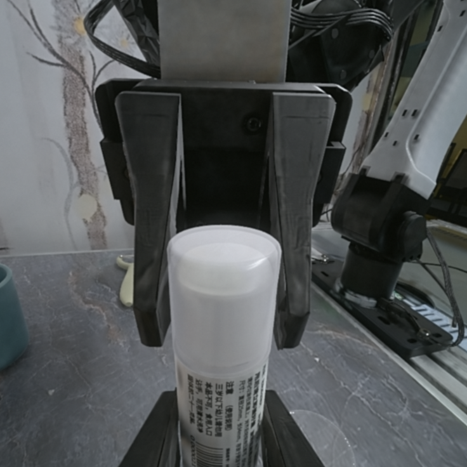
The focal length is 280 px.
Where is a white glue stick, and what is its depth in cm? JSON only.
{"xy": [224, 419], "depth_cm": 6.9}
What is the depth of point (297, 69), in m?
0.168
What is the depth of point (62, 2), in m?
0.399
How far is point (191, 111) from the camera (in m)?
0.101
